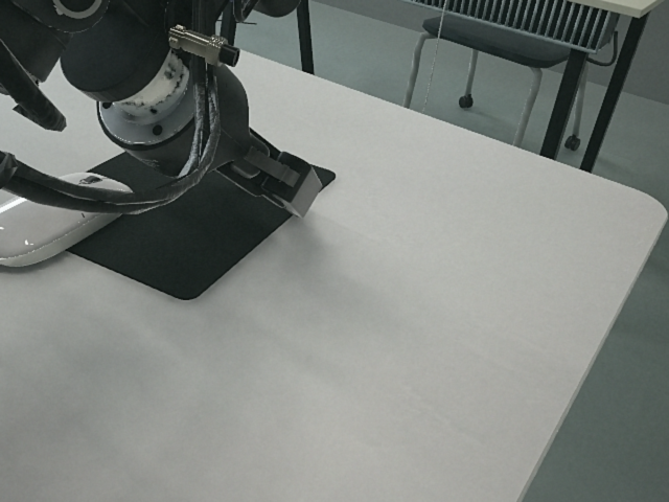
> closer one? pixel <343, 144> / pixel <596, 450>
pixel <343, 144>
> closer one? pixel <54, 491> / pixel <169, 361>
pixel <54, 491>
> closer one? pixel <237, 317> / pixel <278, 228>
pixel <237, 317>
> How far off is pixel <237, 317> from pixel <278, 228> in centimetres?
roughly 10.4 centimetres
> Find the depth of pixel <295, 157>. [centimetres]
roughly 38.9 centimetres
> How far are pixel <596, 450> and pixel <169, 361> from each other in centimetres?
roughly 118.0 centimetres
